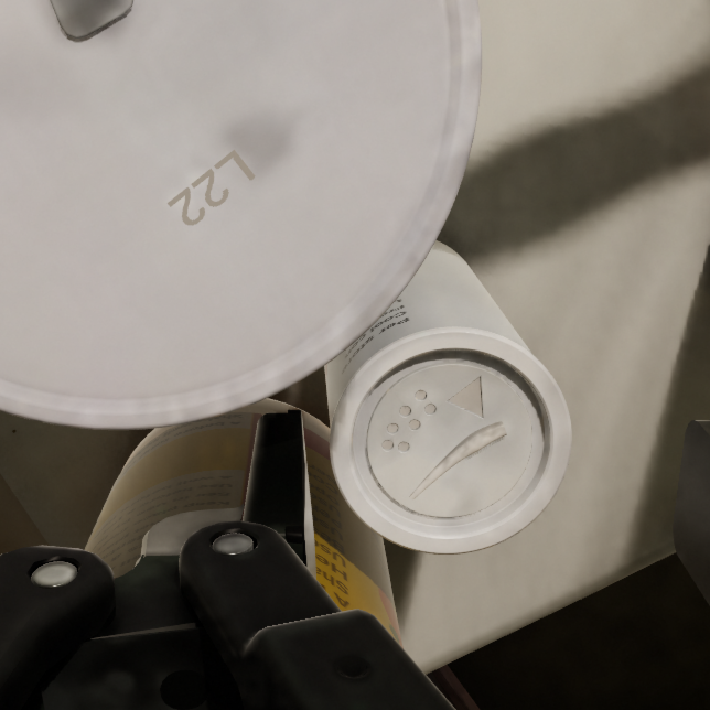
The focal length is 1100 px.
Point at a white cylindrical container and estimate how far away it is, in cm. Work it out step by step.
Location: (472, 419)
Endpoints: (339, 491), (528, 348)
Size in pixels = √((528 − 339)² + (491 − 348)²) = 237 px
Physical size ≈ 4.0 cm
Depth = focal length × physical size ÷ size in pixels = 1100 × 4.0 ÷ 237 = 18.6 cm
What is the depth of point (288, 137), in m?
0.127
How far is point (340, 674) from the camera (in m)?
0.089
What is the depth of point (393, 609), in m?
0.216
